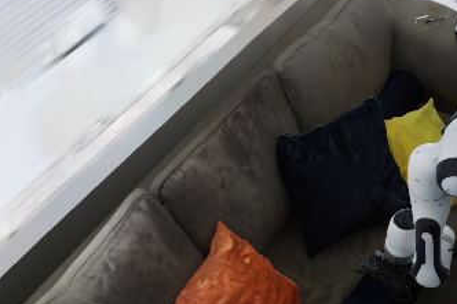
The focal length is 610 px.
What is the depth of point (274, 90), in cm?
202.7
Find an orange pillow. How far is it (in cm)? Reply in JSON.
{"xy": [237, 288], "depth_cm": 176.1}
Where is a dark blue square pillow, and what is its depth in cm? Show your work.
Pixel: (364, 182)
Opposite edges: (287, 195), (394, 159)
Span in pixels = √((394 − 287)² + (195 − 159)²) = 113 px
True span ≈ 38.5 cm
Depth = focal length × true span ÷ span in pixels = 610 × 38.5 ÷ 113 = 207.8 cm
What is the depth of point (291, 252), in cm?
211.2
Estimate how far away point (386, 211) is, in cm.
209.7
